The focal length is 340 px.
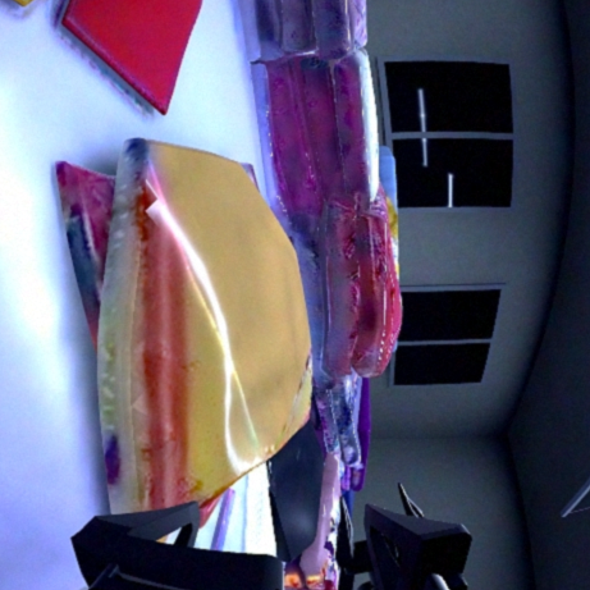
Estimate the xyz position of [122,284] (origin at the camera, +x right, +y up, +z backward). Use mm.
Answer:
(-95, 5, -171)

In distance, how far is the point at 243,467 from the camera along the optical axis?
0.839 ft

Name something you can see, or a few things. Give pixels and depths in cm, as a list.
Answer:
- mottled red packet (338, 251): 56.0 cm
- dark magenta slab (314, 67): 44.4 cm
- tan-yellow slab (195, 236): 20.8 cm

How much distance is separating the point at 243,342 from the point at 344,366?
1.522 ft

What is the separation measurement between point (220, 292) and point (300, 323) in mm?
193

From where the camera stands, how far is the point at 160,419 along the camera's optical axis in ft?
0.62

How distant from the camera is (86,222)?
0.17 meters

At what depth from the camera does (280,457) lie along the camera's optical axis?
54.0cm

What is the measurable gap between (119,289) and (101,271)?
20 mm

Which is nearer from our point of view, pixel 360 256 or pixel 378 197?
pixel 360 256

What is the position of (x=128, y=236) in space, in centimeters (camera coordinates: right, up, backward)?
(-9.3, 3.2, -17.3)

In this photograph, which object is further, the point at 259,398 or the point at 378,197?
the point at 378,197

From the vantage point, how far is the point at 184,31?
0.741 feet

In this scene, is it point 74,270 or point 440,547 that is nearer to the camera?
point 440,547

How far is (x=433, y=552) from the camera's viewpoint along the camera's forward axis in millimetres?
86

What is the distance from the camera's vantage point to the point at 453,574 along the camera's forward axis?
0.09m

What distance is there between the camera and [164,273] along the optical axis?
187mm

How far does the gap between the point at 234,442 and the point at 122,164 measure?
0.21 m
